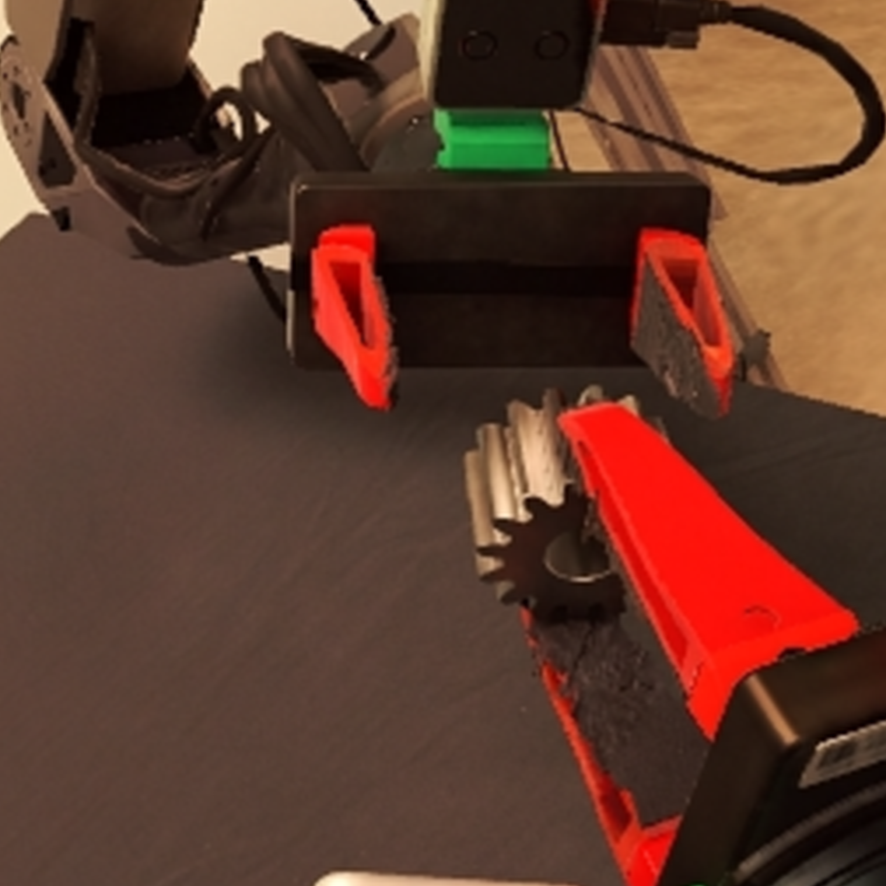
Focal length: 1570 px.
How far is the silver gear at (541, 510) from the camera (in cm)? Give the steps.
Real size ≈ 4.0 cm
Opposite edges: (530, 410), (553, 605)
Apparent size = √((553 - 530)² + (605 - 410)²) = 196 px
Depth = focal length · real size / apparent size = 1570 · 4.0 / 196 = 32.0 cm
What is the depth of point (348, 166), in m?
0.447
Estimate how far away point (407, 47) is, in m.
0.516
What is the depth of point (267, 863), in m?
0.599
